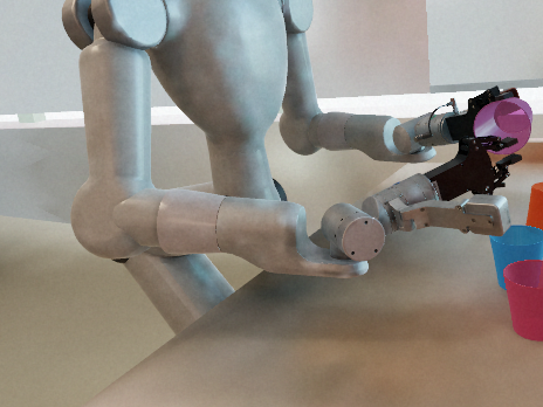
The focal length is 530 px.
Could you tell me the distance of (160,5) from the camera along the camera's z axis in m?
0.797

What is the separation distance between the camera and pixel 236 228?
688mm

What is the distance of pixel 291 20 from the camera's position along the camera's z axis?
1.083 m

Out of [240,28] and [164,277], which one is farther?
[164,277]

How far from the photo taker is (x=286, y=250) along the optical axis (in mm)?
677

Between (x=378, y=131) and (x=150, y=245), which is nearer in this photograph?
(x=150, y=245)

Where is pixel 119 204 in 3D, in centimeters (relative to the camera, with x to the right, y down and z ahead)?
(-20.6, 0.1, 73.6)

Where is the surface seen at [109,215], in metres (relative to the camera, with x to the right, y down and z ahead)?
(-0.222, 0.017, 0.740)

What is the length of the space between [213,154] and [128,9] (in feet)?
1.095

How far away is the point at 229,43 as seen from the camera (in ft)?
2.844

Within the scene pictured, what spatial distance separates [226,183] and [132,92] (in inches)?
11.87

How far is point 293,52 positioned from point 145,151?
0.499 meters

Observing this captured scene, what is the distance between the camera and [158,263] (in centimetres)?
120.7

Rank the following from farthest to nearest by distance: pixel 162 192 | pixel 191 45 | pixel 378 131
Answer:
1. pixel 378 131
2. pixel 191 45
3. pixel 162 192

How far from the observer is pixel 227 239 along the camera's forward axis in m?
0.694

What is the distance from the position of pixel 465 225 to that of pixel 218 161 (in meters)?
0.529

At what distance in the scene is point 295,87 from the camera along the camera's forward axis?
1182 millimetres
